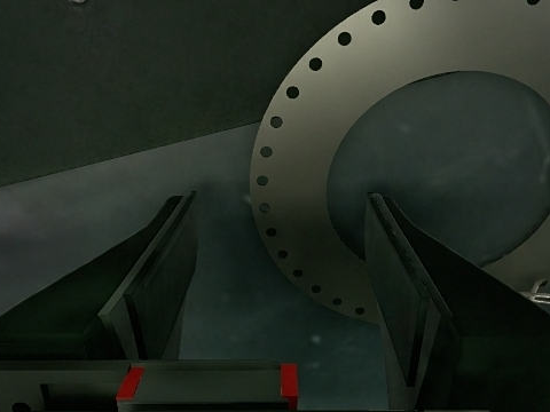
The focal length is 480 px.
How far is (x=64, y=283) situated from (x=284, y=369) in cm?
5.5

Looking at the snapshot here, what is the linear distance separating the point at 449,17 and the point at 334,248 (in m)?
0.09

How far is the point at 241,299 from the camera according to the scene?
0.675 ft

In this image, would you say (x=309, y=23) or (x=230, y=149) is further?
(x=230, y=149)

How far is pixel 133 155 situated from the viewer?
17.0 centimetres

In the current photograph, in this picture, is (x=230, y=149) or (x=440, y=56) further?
(x=230, y=149)

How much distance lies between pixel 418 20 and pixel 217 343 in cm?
15.9

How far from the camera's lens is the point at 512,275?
192mm

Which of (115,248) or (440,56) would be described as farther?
(440,56)

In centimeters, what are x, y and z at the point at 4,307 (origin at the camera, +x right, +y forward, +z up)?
(-11.7, 21.0, -4.4)

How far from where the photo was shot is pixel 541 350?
90 mm

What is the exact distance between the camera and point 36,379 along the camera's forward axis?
0.280 feet

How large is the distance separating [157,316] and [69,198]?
3.25 inches

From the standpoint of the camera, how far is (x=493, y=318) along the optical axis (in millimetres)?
95

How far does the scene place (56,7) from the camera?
0.14 metres

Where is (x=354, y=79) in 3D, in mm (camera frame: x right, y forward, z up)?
(25, 151, 40)

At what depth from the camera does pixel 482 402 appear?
9.6 centimetres

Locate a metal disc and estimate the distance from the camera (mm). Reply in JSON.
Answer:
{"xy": [330, 110], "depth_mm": 156}
